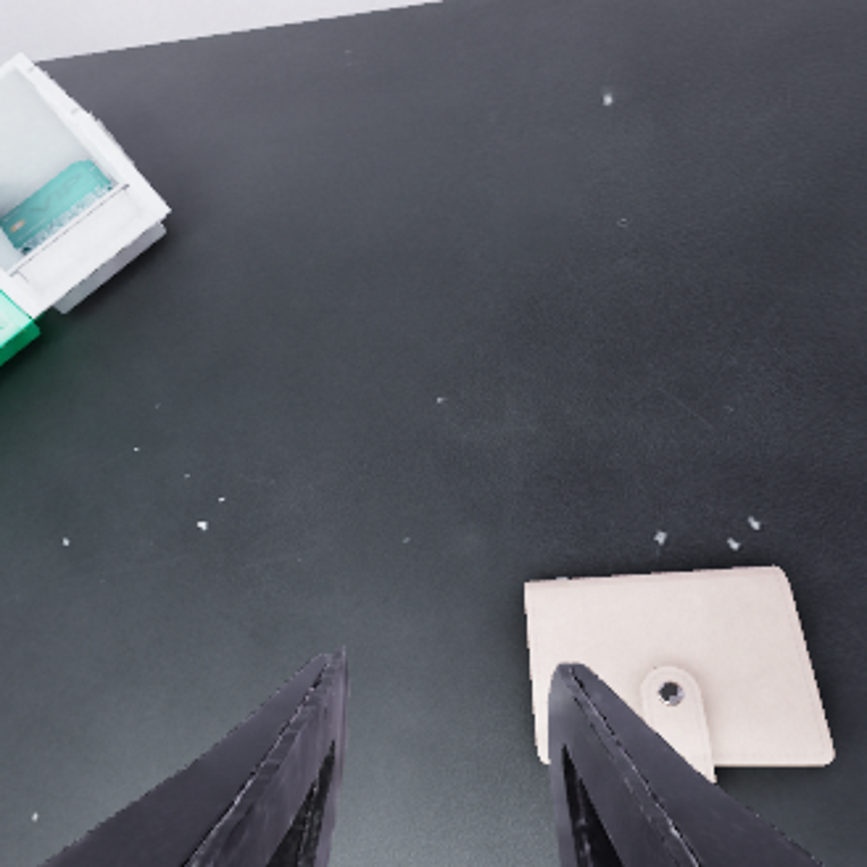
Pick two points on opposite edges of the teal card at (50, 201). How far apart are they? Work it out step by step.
Physical size: about 8.6 cm
Endpoints: (6, 236), (89, 172)
Size in pixels = sqrt((89 - 6)^2 + (236 - 172)^2) = 105 px
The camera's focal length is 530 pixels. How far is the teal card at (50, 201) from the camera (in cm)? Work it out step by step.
Depth = focal length * physical size / size in pixels = 530 * 8.6 / 105 = 43.4 cm
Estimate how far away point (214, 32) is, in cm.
51.6
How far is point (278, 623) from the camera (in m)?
0.27
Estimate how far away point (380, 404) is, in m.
0.31
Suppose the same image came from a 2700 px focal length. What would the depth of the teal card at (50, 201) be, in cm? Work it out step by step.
Depth = focal length * physical size / size in pixels = 2700 * 8.6 / 105 = 221.1 cm
